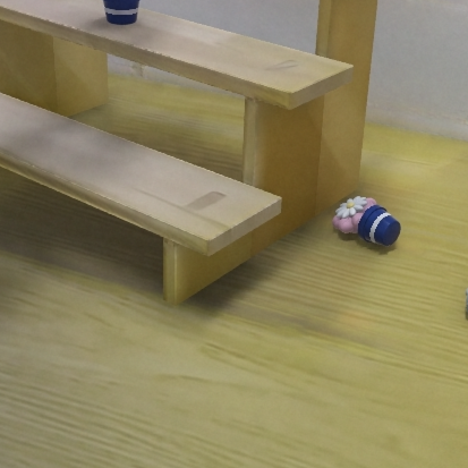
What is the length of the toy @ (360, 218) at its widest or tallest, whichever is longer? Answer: Approximately 40 mm
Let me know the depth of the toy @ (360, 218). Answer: Approximately 519 mm
